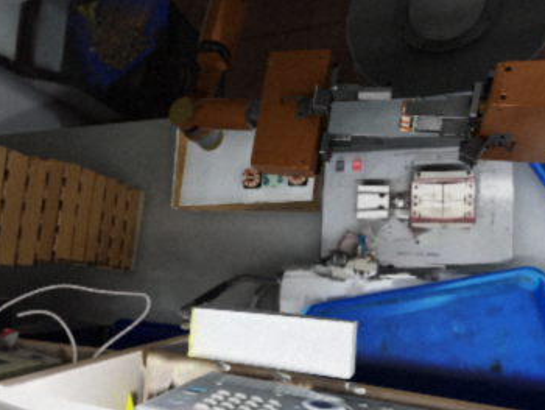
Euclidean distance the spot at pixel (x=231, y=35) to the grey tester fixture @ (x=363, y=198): 0.33 m
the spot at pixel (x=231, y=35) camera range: 0.63 m
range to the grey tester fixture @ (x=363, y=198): 0.59 m
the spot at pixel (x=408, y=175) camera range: 0.61 m
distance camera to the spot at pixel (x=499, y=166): 0.57 m
